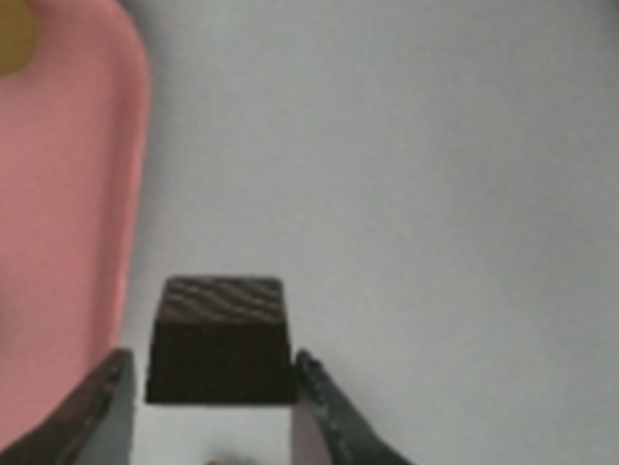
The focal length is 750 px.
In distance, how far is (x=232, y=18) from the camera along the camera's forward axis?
23.9 cm

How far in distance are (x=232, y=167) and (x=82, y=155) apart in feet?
0.17

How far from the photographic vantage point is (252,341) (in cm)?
12.5

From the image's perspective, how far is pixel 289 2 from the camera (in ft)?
0.78

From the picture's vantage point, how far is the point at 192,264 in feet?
0.89

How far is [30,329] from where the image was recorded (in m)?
0.27

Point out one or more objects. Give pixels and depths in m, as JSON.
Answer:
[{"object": "dark rectangular chocolate", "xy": [232, 341], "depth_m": 0.125}]

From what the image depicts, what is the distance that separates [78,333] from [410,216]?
13.0 centimetres

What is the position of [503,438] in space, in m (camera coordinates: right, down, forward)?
(0.078, 0.087, 0.315)

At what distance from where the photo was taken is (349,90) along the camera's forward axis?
0.25 metres

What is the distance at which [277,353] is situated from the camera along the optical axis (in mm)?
126

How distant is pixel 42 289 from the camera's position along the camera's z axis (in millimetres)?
265

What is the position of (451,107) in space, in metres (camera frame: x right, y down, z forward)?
(0.044, -0.039, 0.257)
